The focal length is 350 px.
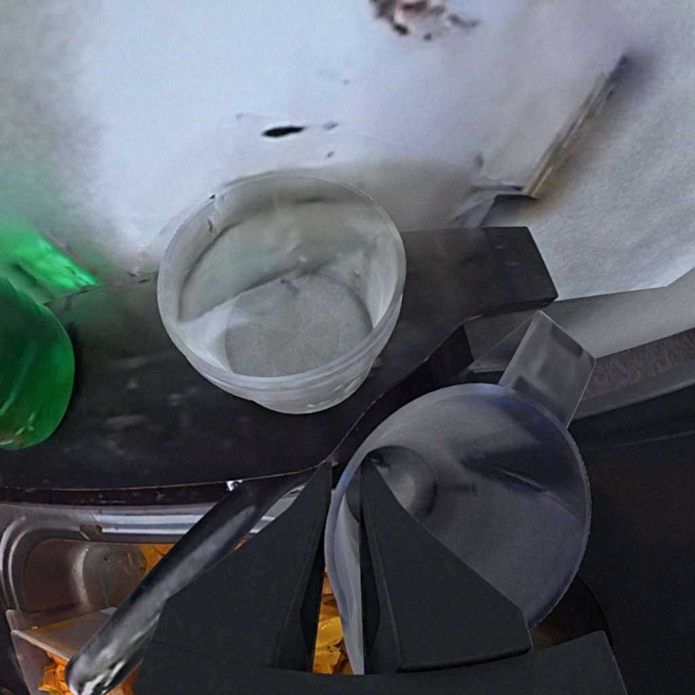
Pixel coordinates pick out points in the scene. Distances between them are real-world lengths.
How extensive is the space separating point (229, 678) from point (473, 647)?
0.104 feet

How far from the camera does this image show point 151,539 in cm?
27.8

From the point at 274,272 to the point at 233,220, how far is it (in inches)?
2.26

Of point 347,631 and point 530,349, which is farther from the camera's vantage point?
point 530,349

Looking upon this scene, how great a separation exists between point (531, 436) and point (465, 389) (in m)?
0.040

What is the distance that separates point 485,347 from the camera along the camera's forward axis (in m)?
0.609

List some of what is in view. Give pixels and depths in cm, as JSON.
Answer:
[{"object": "translucent plastic container", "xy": [294, 265], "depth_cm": 18.7}]

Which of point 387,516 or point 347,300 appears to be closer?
point 387,516

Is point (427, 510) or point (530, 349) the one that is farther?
point (427, 510)

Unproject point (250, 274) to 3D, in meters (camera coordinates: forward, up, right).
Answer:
(0.176, 0.039, -0.052)

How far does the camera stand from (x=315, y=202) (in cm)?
13.6

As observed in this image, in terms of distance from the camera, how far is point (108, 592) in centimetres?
35.2

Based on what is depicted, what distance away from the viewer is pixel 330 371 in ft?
0.325

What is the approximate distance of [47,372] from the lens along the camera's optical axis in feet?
0.438

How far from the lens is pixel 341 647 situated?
30.5 centimetres

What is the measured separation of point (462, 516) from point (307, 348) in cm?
13.5

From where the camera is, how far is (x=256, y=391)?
10.6 cm

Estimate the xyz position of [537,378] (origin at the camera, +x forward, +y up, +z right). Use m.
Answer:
(0.104, -0.010, 0.064)
